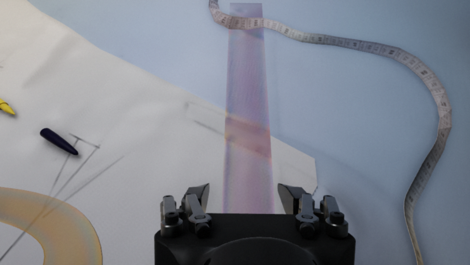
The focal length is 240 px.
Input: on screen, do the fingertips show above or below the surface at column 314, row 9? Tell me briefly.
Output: In the image, the fingertips are below the surface at column 314, row 9.
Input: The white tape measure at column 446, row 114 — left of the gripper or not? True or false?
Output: False.
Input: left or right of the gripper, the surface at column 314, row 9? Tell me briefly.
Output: The surface at column 314, row 9? right.
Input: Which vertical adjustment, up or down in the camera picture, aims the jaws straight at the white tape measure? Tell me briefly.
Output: Move up in the image.
